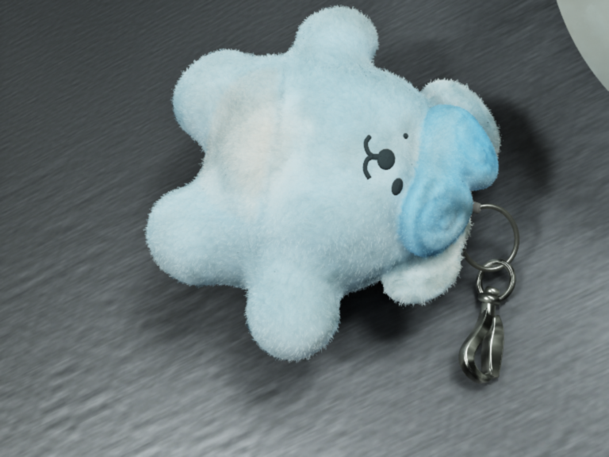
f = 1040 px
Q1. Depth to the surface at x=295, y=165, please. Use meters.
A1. 0.261 meters

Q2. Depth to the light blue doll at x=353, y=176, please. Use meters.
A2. 0.258 meters

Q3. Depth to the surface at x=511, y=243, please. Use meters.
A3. 0.288 meters

